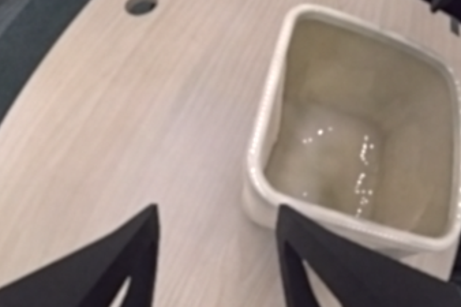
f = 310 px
the spot at column 349, row 11 in-plane TCP correction = 20.5 cm right / 8.5 cm up
the spot at column 171, row 60 in-plane TCP correction = 4.9 cm left / 1.0 cm up
the white ring at column 460, row 153 distance from fingertips = 18.6 cm
the spot at column 171, row 60 ahead of fingertips along the gripper's axis = 28.5 cm
